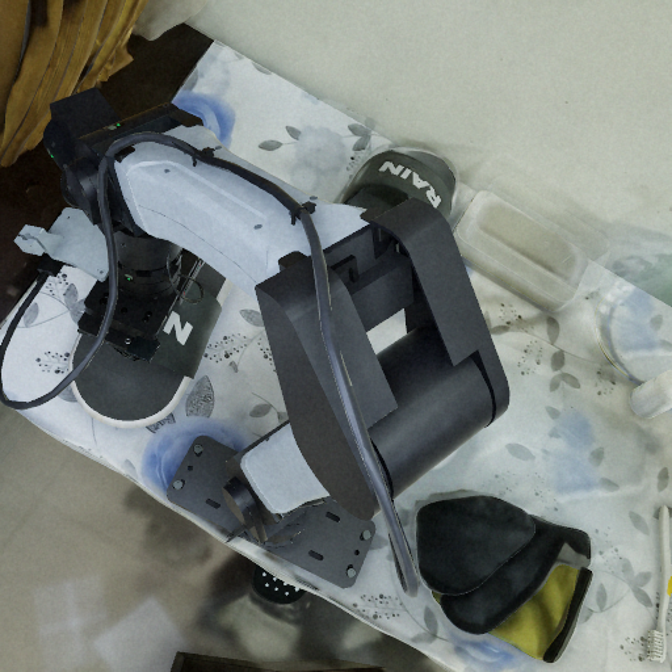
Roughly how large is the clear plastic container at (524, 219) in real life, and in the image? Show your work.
Real size ~ 18.0 cm
Opposite edges: (468, 204), (597, 285)
Apparent size = sqrt((597 - 468)**2 + (285 - 204)**2) = 152 px
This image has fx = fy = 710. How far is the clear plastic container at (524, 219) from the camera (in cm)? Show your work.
Distance = focal length * real size / apparent size = 710 * 18.0 / 152 = 84.1 cm
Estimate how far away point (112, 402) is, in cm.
67.7
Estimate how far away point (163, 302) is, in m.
0.599
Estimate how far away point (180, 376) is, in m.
0.704
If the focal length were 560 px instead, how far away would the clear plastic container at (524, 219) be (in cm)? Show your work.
Distance = focal length * real size / apparent size = 560 * 18.0 / 152 = 66.3 cm
